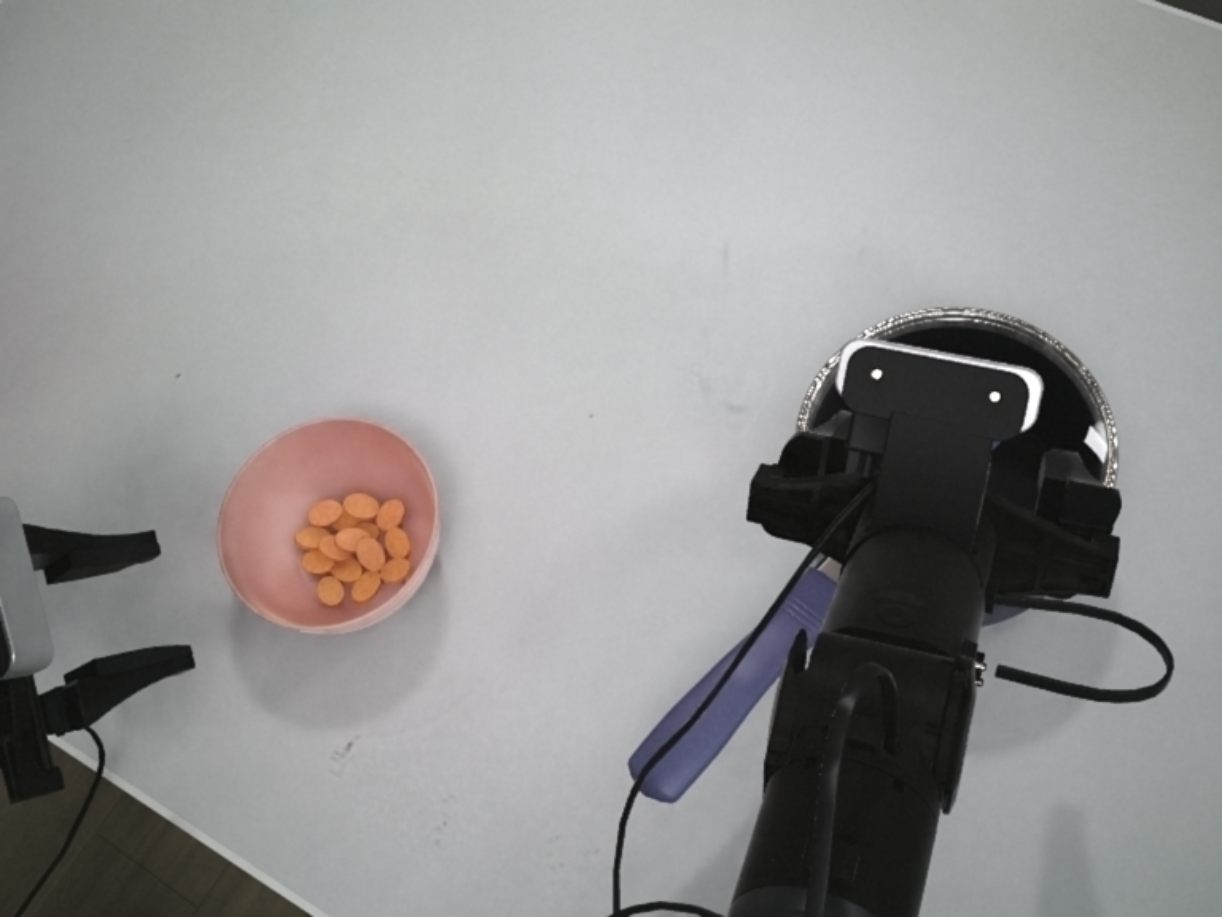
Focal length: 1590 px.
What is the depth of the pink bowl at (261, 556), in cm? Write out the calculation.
Actual size ≈ 12.7 cm
Edges: (218, 525), (438, 525)
Size in pixels = 438 − 218 = 220 px
Distance from the camera = focal length × actual size / size in pixels = 1590 × 12.7 / 220 = 91.8 cm
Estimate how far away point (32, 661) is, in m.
0.667
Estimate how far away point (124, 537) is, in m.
0.784
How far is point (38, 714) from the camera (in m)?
0.742
